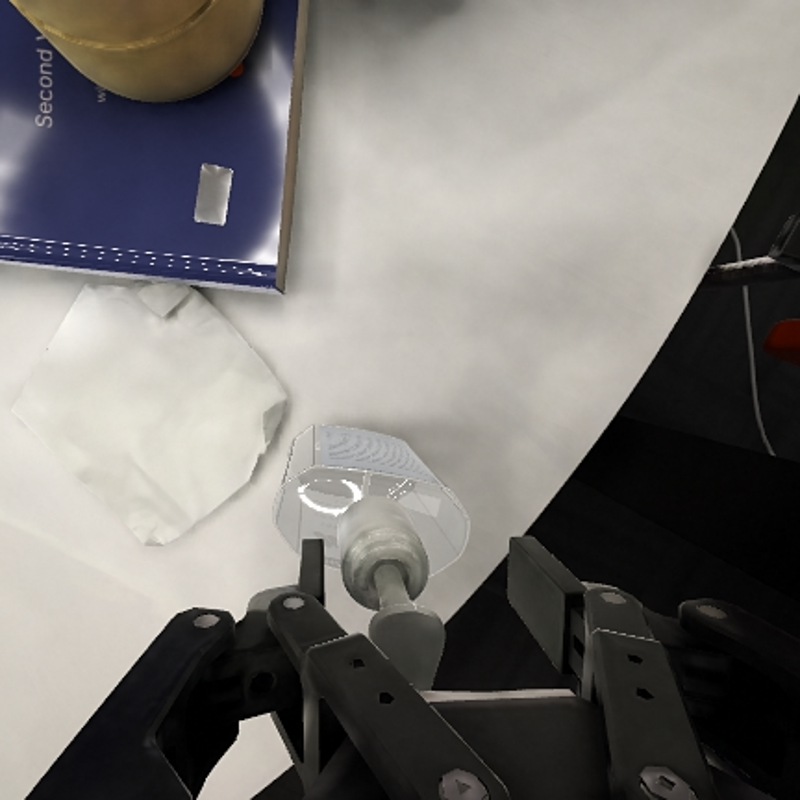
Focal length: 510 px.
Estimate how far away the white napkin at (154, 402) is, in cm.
27.8
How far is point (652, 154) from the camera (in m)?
0.272
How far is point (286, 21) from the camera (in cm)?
21.7
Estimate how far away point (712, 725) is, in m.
0.107
